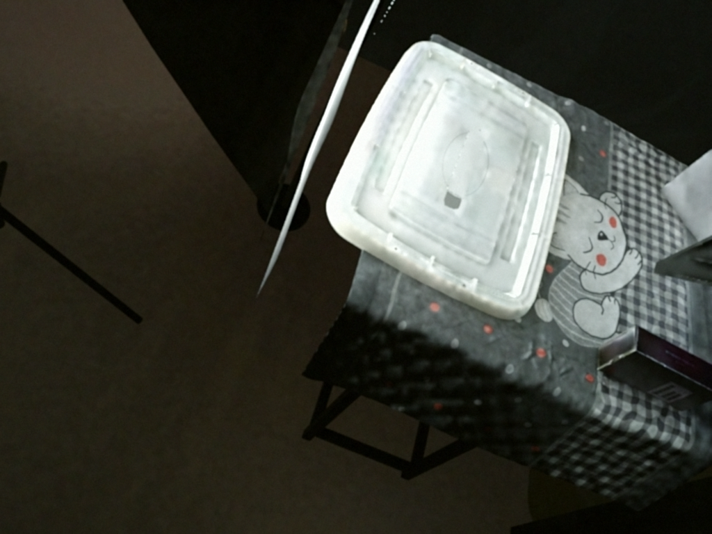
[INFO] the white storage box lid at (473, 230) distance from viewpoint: 76 cm
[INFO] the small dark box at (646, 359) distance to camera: 69 cm
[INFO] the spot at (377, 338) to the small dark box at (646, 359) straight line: 30 cm
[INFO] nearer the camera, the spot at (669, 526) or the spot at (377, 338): The spot at (377, 338)
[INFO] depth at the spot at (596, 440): 74 cm
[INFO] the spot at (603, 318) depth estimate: 78 cm
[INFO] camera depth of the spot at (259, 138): 73 cm
